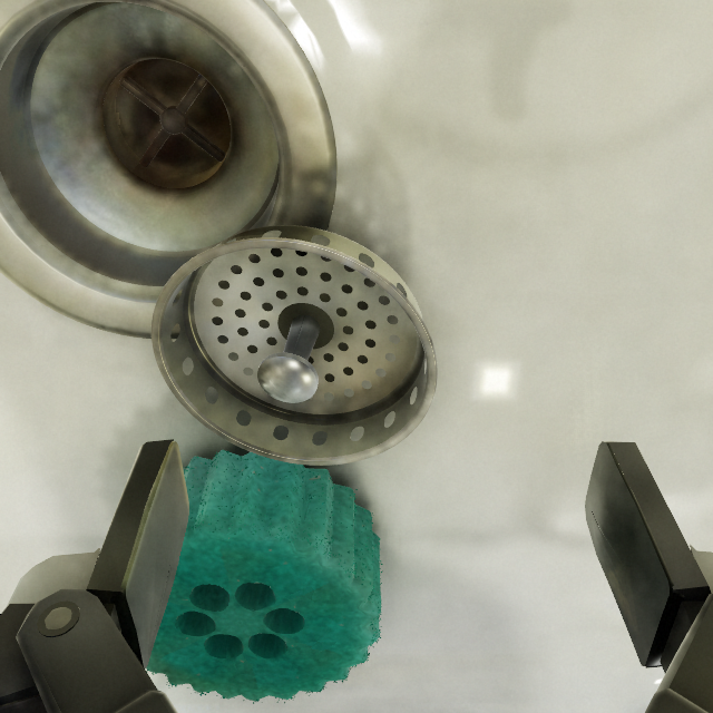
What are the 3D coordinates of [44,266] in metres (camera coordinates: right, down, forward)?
(-0.098, -0.028, 0.213)

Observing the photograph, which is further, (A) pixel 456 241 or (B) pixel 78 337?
(B) pixel 78 337

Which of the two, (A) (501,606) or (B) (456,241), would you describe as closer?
(B) (456,241)

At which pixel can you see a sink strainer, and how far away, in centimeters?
(295, 306), 20.4 centimeters

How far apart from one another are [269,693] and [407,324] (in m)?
0.16

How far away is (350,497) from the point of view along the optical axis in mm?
253

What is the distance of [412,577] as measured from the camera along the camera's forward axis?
28.5 cm

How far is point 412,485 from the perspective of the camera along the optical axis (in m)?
0.26

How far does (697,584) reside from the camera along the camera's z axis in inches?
4.23

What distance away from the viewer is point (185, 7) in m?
0.17

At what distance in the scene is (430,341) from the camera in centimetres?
18.0

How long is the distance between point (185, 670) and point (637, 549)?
19.6 cm

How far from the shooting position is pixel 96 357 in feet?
0.76

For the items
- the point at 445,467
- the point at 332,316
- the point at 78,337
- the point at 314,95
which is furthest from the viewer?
the point at 445,467

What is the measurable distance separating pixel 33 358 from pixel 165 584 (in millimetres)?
132

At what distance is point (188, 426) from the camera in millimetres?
246

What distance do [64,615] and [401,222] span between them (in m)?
0.14

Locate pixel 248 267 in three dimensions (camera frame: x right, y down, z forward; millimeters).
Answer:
(-31, -25, 196)
